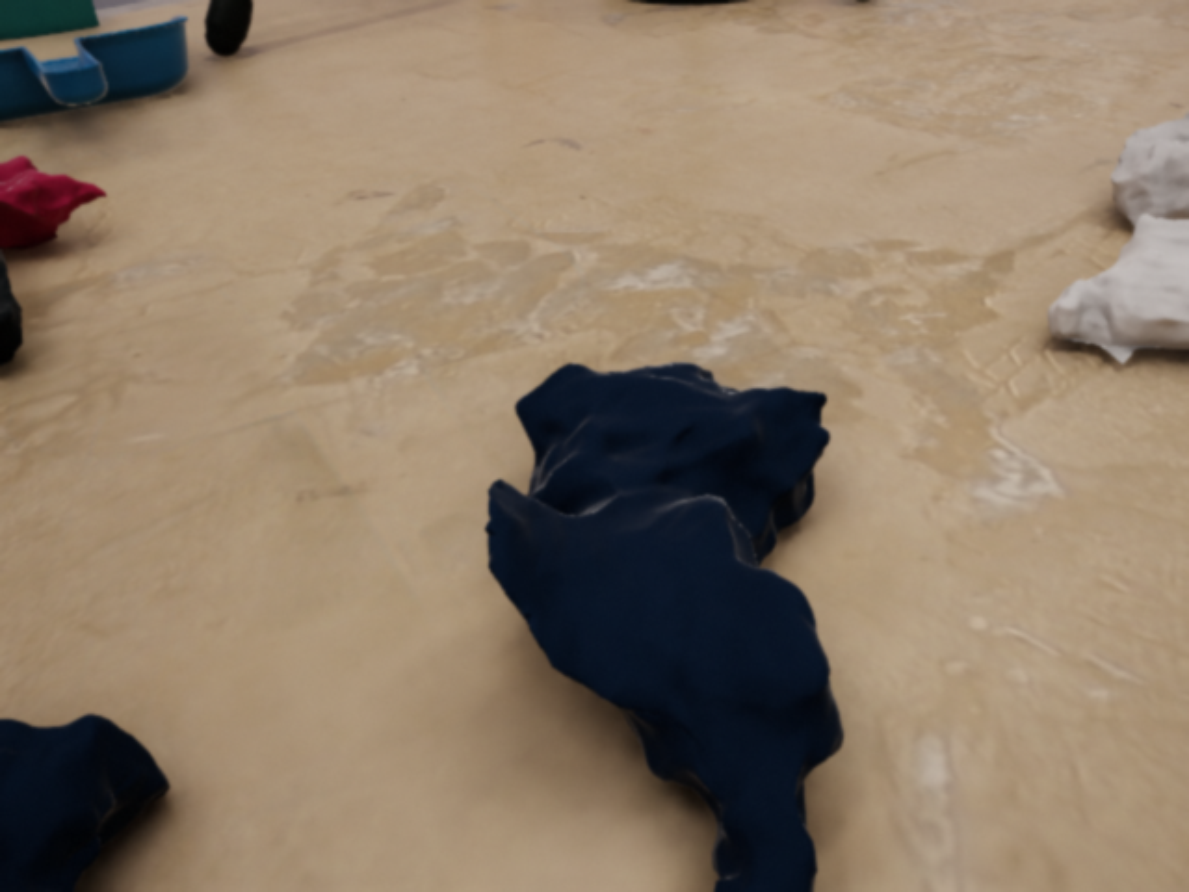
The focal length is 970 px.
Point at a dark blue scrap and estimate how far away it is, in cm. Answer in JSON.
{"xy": [705, 677], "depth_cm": 10.7}
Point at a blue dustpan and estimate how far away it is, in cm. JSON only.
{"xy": [155, 58], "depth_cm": 38.0}
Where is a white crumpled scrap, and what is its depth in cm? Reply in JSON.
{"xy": [1160, 309], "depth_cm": 19.0}
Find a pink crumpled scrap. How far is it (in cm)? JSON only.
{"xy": [51, 199], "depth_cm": 25.5}
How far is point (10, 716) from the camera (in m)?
0.132
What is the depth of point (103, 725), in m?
0.108
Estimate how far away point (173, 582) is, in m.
0.153
